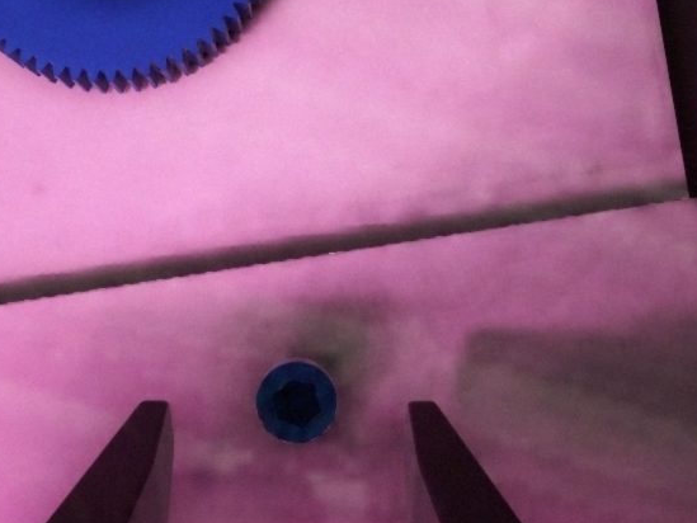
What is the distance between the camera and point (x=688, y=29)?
18.5 cm

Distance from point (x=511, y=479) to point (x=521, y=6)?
8.7 cm

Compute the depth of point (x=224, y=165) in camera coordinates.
17.3 cm

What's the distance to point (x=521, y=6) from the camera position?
17.6 cm

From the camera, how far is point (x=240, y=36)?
17.4 cm

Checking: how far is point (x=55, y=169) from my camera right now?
17.2 cm

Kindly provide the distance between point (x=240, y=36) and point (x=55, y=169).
4.3 cm

